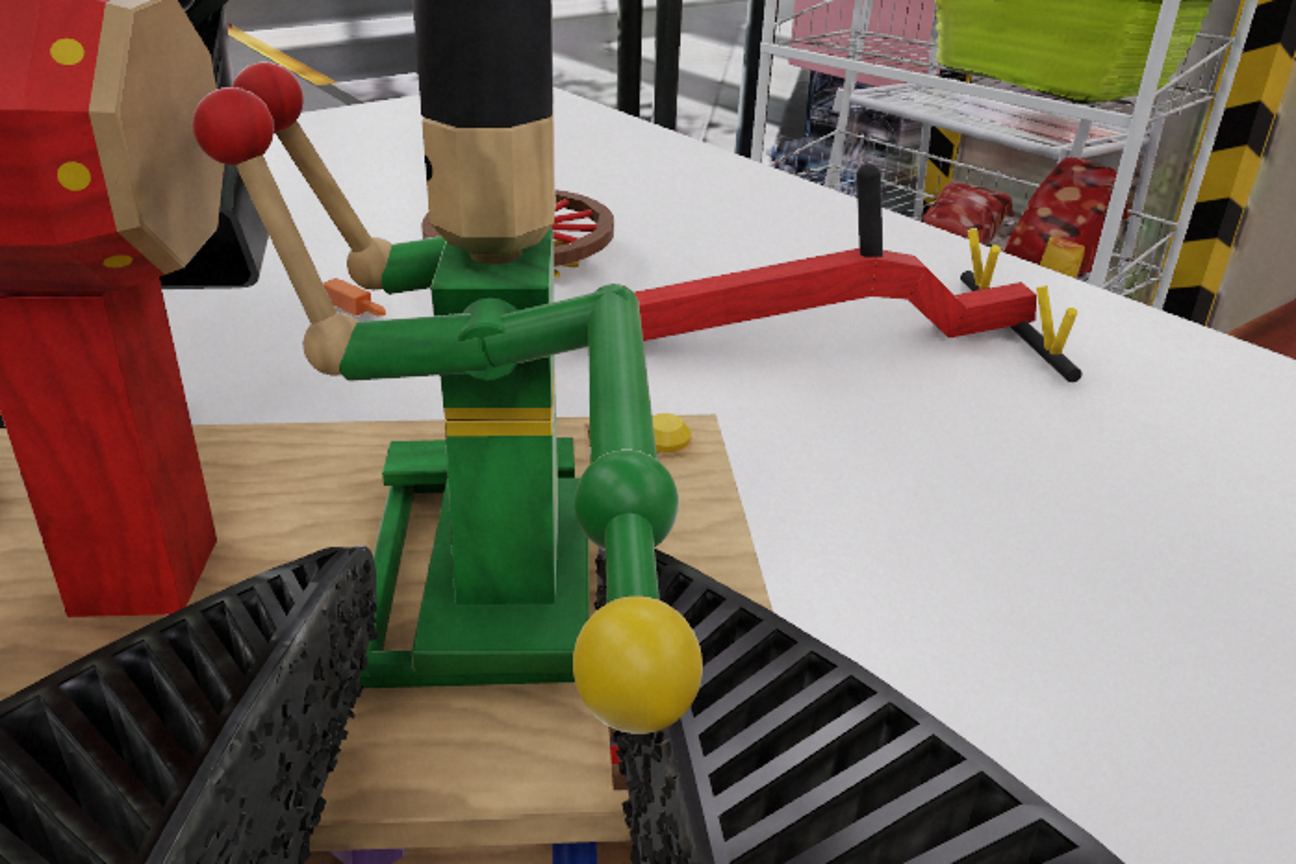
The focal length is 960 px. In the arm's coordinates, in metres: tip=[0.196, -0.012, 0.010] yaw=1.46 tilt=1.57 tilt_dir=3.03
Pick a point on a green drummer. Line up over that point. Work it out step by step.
Green drummer: at (481, 106)
Where the gripper would land: (500, 758)
Offset right in the picture ≈ 0.000 m
Offset up in the picture ≈ 0.020 m
Picture right, in the arm's axes = (cos(yaw), sin(yaw)) = (cos(1.46), sin(1.46)) = (0.111, 0.994)
Picture up, in the arm's axes = (-sin(yaw), cos(yaw)) = (-0.994, 0.111)
Move = offset right * picture right + offset up * picture up = 0.000 * (0.111, 0.994) + 0.020 * (-0.994, 0.111) = (-0.020, 0.002) m
New position = tip + move = (0.196, -0.012) + (-0.020, 0.002) = (0.176, -0.010) m
Distance to move = sqrt((-0.020)^2 + 0.002^2) = 0.02010 m
Lined up before moving (within 0.02 m)? 0.02010 >= 0.02, so no
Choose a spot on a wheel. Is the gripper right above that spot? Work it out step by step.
Wheel: at (601, 234)
Where the gripper would land: (500, 758)
Offset right in the picture ≈ 0.018 m
Offset up in the picture ≈ 0.371 m
Picture right, in the arm's axes = (cos(yaw), sin(yaw)) = (cos(1.46), sin(1.46)) = (0.111, 0.994)
Picture up, in the arm's axes = (-sin(yaw), cos(yaw)) = (-0.994, 0.111)
Move = offset right * picture right + offset up * picture up = 0.018 * (0.111, 0.994) + 0.371 * (-0.994, 0.111) = (-0.367, 0.059) m
New position = tip + move = (0.196, -0.012) + (-0.367, 0.059) = (-0.171, 0.047) m
Distance to move = sqrt((-0.367)^2 + 0.059^2) = 0.372 m
Lined up (within 0.02 m)? 0.372 >= 0.02, so no
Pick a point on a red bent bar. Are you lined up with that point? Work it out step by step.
Red bent bar: at (703, 306)
Where the gripper would land: (500, 758)
Offset right in the picture ≈ 0.062 m
Offset up in the picture ≈ 0.297 m
Picture right, in the arm's axes = (cos(yaw), sin(yaw)) = (cos(1.46), sin(1.46)) = (0.111, 0.994)
Picture up, in the arm's axes = (-sin(yaw), cos(yaw)) = (-0.994, 0.111)
Move = offset right * picture right + offset up * picture up = 0.062 * (0.111, 0.994) + 0.297 * (-0.994, 0.111) = (-0.288, 0.095) m
New position = tip + move = (0.196, -0.012) + (-0.288, 0.095) = (-0.092, 0.083) m
Distance to move = sqrt((-0.288)^2 + 0.095^2) = 0.303 m
Lined up (within 0.02 m)? 0.303 >= 0.02, so no
